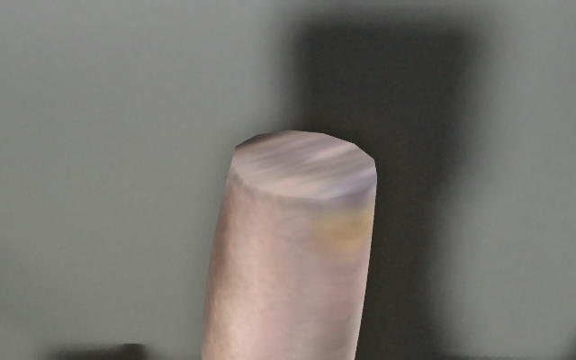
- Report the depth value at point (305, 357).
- 8.9 centimetres
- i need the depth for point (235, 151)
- 8.9 centimetres
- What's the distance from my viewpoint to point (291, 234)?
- 8.1 centimetres
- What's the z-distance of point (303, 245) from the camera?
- 8.2 centimetres
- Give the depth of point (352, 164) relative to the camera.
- 8.9 centimetres
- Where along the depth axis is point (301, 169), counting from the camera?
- 8.6 centimetres
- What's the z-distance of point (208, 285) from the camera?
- 9.3 centimetres
